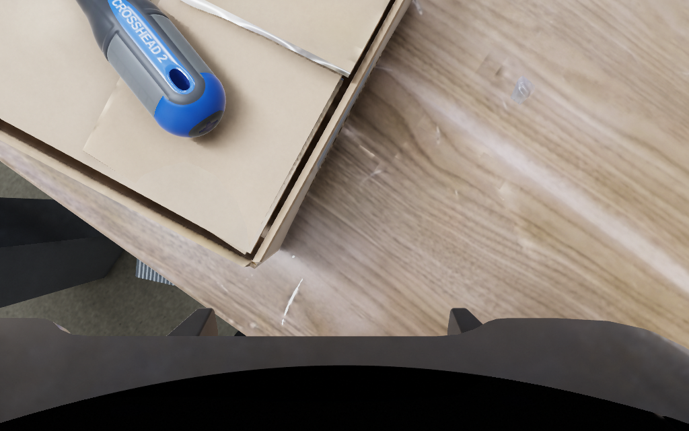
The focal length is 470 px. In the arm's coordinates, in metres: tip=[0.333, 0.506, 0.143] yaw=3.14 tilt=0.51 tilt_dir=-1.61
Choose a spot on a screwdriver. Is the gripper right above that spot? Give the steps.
Screwdriver: pixel (147, 40)
Going straight down, the gripper lands at: (334, 253)
Gap right in the image ≈ -0.078 m
Gap up in the image ≈ 0.103 m
Image right, in the arm's axes = (cos(yaw), sin(yaw)) = (cos(3.14), sin(3.14)) = (-1.000, 0.002)
Image up, in the arm's axes = (-sin(yaw), cos(yaw)) = (-0.002, -1.000)
Move = gap right · image right + gap up · image up = -0.078 · (-1.000, 0.002) + 0.103 · (-0.002, -1.000) = (0.078, -0.103) m
New position = tip + move = (0.333, 0.506) + (0.078, -0.103) = (0.411, 0.403) m
Length of the move = √(0.078² + (-0.103)²) = 0.129 m
Lined up (within 0.02 m)? 0.129 ≥ 0.02, so no
